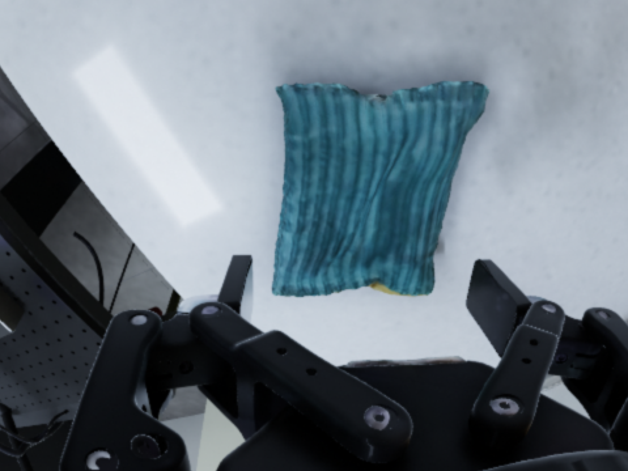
[request] How should the jaws travel relative to themselves to get to the teal sponge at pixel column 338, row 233 (cm)?
[reply] 0.7 to the left; 0.6 up; 2.0 forward
[request] Alignment to pixel column 309, row 152, two components please: lateral and vertical. [cm]
[reply] 2.1 to the left; 4.4 up
[request] sideways offset pixel column 127, row 174 vs gripper
[cm]
[reply] 10.5 to the left
[request] Sideways move to line up with pixel column 472, row 115, please. [cm]
[reply] 4.3 to the right
[request] how far forward must the claw go to be level with pixel column 472, row 115
[cm] Number only.
[reply] 0.5
[request] In the hand cam, gripper up or down to aim squarely at pixel column 472, row 115?
[reply] up
[request] Up or down, in the image from the gripper's camera, to point the fingers at pixel column 127, row 174?
[reply] up
